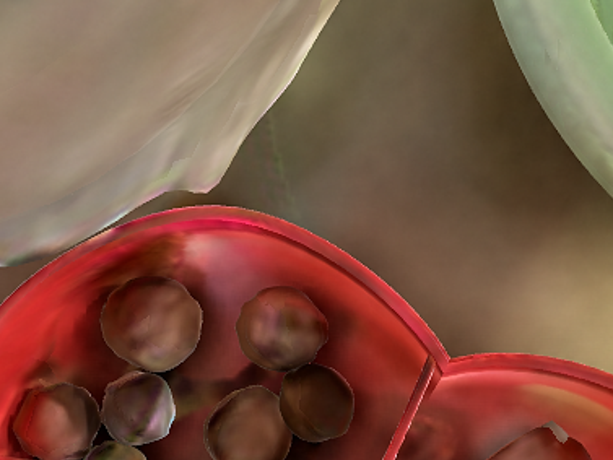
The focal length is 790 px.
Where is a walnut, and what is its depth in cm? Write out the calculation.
Location: (127, 421)
Edges: (138, 371), (138, 445)
Span in the image = 445 - 371 = 74 px
True span ~ 2.3 cm
Depth = focal length * true span / span in the image = 790 * 2.3 / 74 = 24.6 cm
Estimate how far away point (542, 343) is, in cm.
24.3
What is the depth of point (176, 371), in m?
0.254
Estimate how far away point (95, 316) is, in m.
0.242
